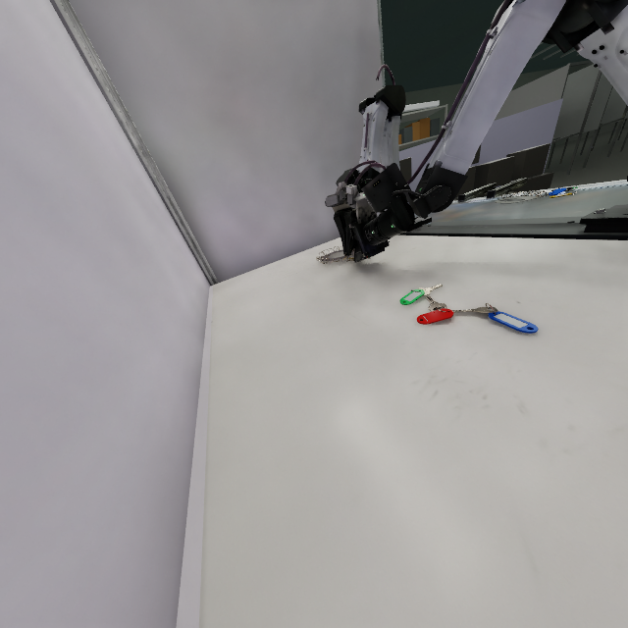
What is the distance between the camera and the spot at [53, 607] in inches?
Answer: about 3.2 inches
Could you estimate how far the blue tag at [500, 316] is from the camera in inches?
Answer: about 10.0 inches
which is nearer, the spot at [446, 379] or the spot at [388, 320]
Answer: the spot at [446, 379]
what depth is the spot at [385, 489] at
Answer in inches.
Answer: about 5.7 inches
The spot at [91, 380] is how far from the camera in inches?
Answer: about 5.6 inches
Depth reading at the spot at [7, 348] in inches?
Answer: about 4.1 inches
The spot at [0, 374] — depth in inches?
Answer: about 3.8 inches
